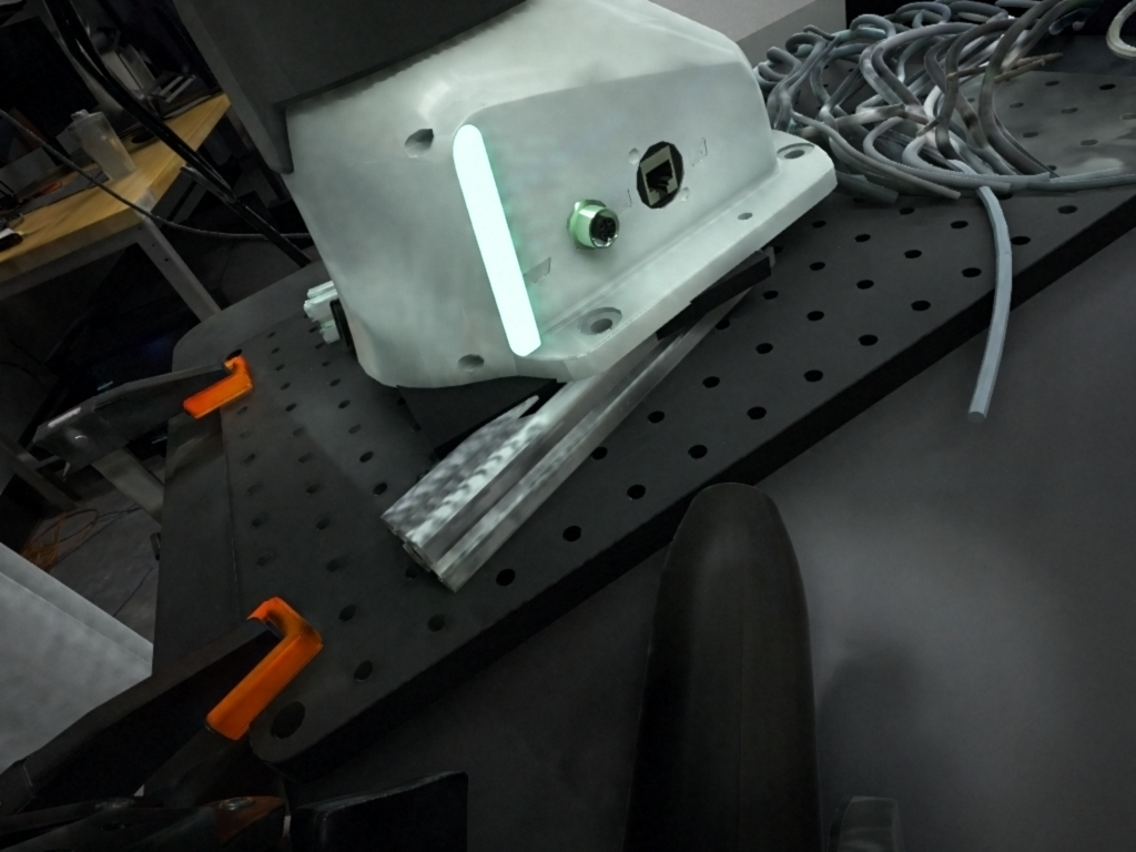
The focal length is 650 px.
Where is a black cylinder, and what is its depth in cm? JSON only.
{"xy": [709, 739], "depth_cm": 12.8}
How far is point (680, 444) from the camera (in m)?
0.224
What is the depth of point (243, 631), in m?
0.201
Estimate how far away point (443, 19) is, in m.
0.185
